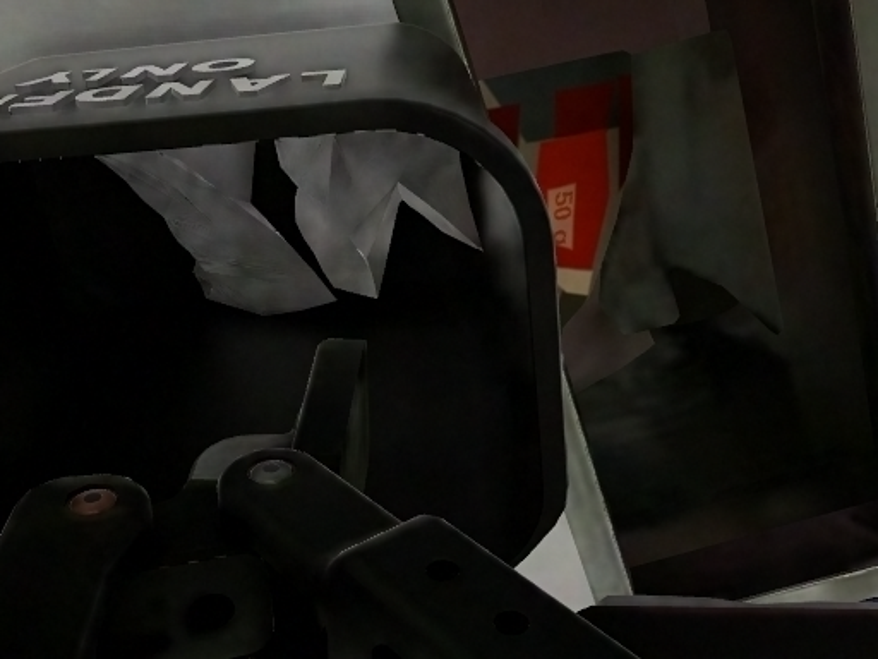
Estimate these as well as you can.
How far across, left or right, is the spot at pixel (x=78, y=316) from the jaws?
Left by 17.2 cm
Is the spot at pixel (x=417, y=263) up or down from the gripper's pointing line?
Down
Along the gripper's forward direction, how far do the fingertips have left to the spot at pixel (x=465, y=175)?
20.1 cm
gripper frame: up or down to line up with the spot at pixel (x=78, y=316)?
Down
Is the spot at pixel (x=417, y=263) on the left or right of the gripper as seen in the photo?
Left
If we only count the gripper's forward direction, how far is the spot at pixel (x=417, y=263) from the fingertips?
20.7 cm
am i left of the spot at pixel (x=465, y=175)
No
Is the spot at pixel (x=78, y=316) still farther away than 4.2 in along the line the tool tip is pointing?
Yes
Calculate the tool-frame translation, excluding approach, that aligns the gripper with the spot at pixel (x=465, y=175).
Left by 2.6 cm and down by 2.3 cm
